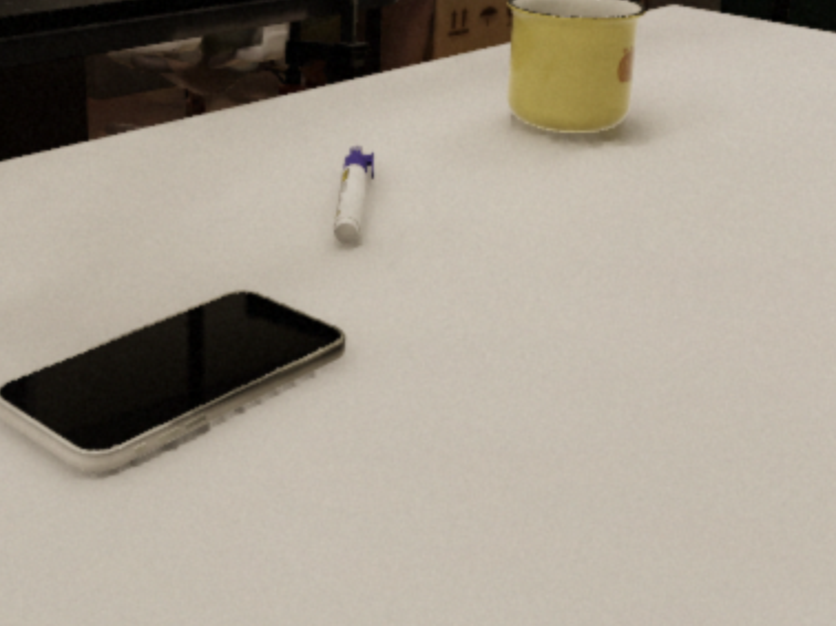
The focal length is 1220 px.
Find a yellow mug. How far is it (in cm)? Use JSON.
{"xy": [591, 36], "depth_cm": 84.1}
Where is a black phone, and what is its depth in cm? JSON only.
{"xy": [129, 381], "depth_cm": 51.0}
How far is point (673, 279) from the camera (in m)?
0.637
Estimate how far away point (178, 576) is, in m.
0.406
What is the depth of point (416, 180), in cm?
77.9
